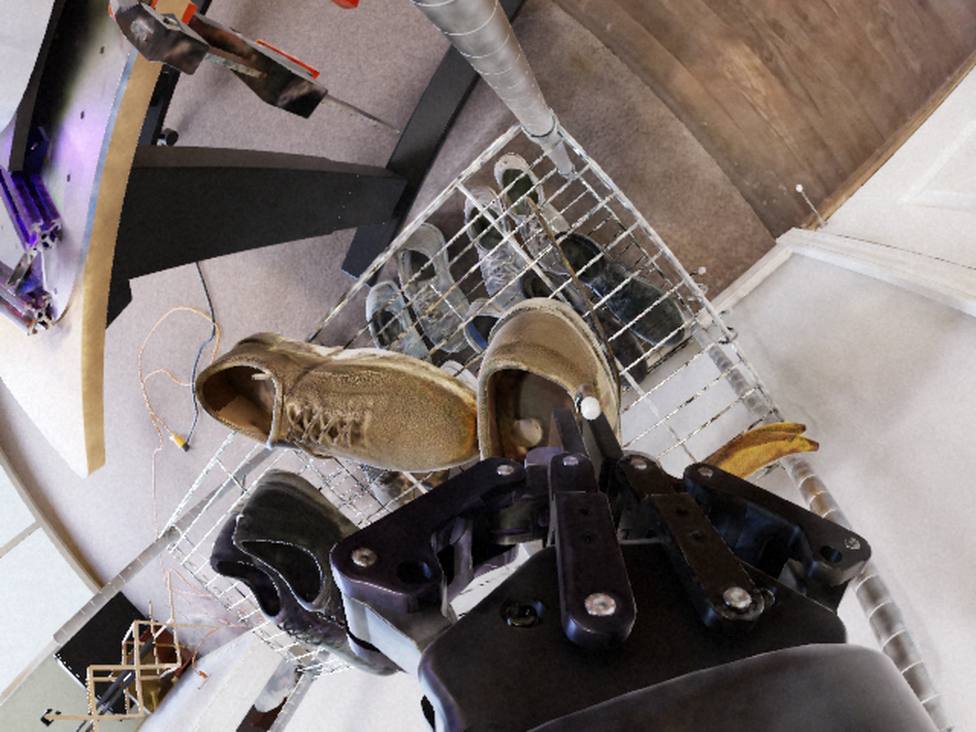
Input: Is the yellow brown banana @ column 748, row 456 less than 30 centimeters from where the fingers end? Write 1 for yes and 0 for no.
Output: 1
Input: Is the brown shoe @ column 409, row 414 less than 13 centimeters from where the fingers end? Write 1 for yes and 0 for no.
Output: 0
